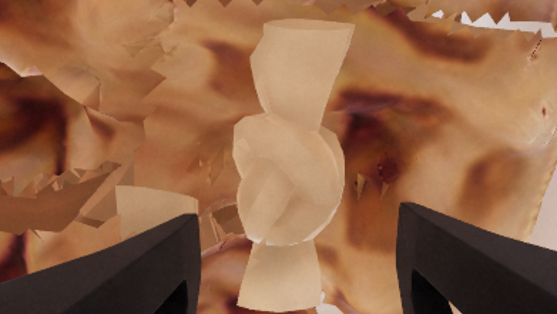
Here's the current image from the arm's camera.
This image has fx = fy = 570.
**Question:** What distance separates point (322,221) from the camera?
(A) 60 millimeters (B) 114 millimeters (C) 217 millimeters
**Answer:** B

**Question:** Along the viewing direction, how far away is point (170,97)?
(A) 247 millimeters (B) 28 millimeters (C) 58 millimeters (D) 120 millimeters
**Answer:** D

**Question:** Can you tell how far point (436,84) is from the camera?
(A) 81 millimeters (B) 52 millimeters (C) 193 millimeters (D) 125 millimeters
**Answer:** D

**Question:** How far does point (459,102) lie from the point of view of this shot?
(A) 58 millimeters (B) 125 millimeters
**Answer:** B

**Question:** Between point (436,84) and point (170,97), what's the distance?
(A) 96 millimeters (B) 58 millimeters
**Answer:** B

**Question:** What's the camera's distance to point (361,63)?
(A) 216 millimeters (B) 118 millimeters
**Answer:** B

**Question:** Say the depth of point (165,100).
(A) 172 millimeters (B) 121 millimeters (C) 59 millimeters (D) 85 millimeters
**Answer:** B

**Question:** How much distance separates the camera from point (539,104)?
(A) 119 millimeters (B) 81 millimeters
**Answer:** A

